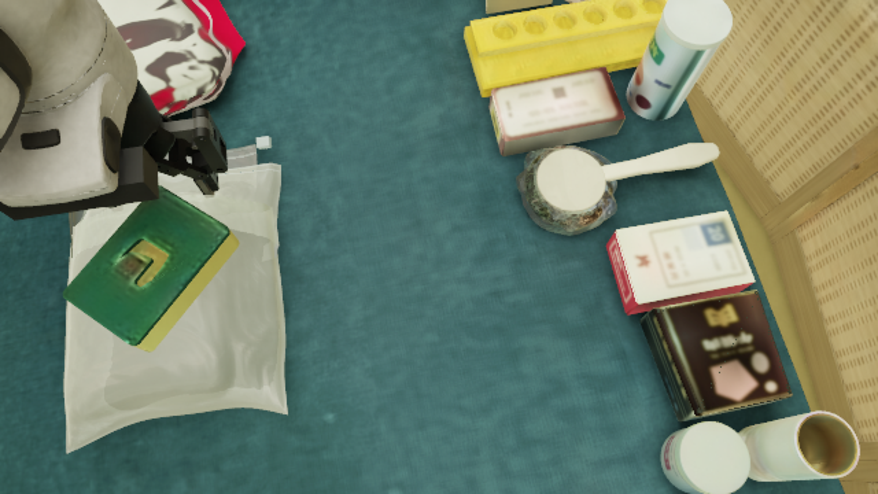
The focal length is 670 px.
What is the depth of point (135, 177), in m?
0.41
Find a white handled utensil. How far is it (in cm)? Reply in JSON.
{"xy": [565, 177], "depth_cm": 60.8}
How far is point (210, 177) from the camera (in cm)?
55.8
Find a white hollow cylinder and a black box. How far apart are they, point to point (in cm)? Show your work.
White hollow cylinder: at (808, 453), depth ~ 51.8 cm
Black box: at (686, 349), depth ~ 54.1 cm
Difference in the image plane ~ 11.6 cm
Depth difference = 54.1 - 51.8 = 2.3 cm
Distance = sqrt(difference in the image plane**2 + depth difference**2) = sqrt(11.6**2 + 2.3**2) = 11.8 cm
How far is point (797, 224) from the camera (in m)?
1.32
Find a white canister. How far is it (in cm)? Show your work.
Pixel: (660, 62)
Edge pixels: (640, 60), (692, 86)
Apparent size = sqrt((692 - 640)**2 + (86 - 60)**2) = 58 px
Real size ~ 5.3 cm
Distance from the camera = focal length * real size / apparent size = 670 * 5.3 / 58 = 61.2 cm
